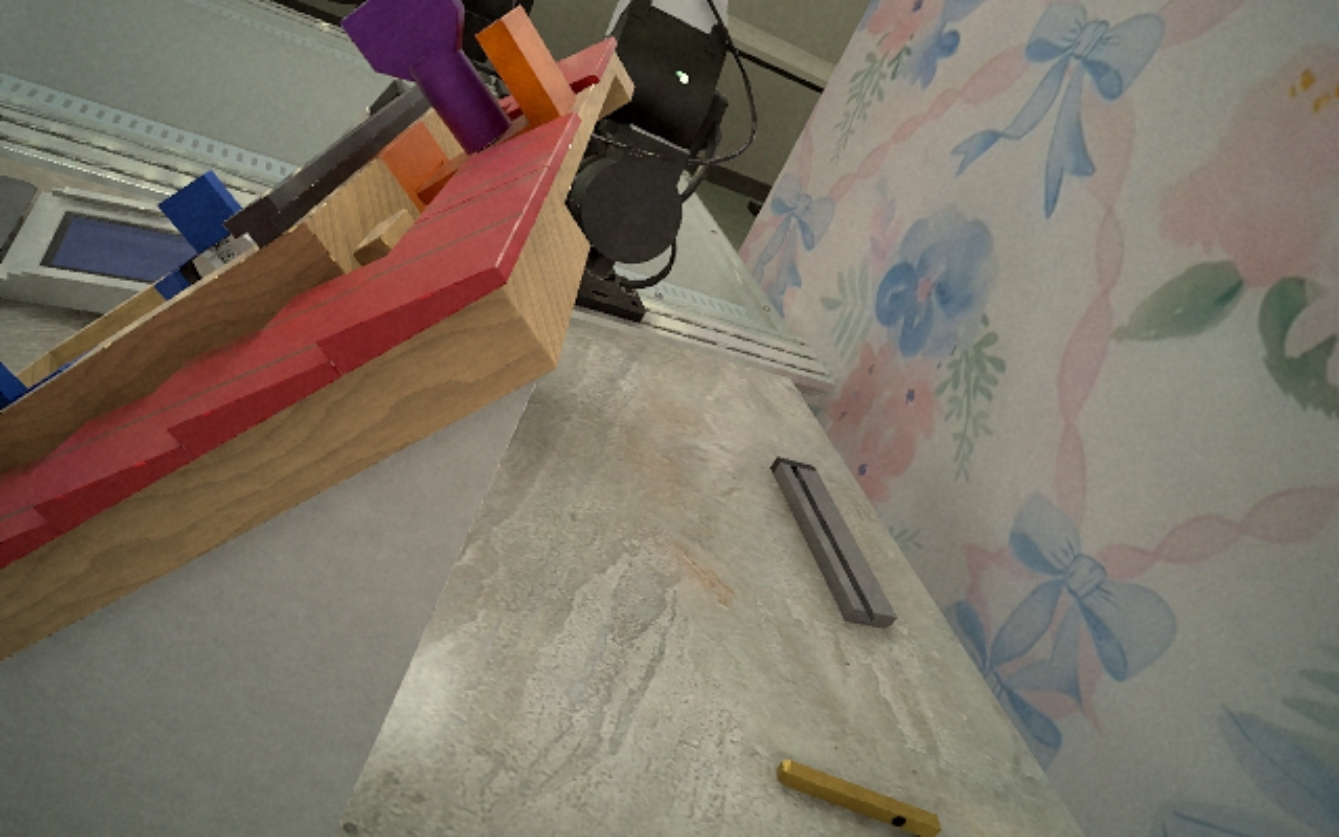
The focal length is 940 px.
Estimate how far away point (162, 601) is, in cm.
16.9
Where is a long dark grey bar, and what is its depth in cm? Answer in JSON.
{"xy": [808, 501], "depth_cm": 69.1}
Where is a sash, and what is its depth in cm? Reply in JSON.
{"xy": [47, 285], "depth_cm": 49.4}
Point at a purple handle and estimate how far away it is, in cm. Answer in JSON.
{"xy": [396, 40], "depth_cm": 23.8}
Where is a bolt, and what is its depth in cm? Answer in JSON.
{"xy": [909, 821], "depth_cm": 46.2}
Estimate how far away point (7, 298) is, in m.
0.492
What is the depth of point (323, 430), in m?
0.148
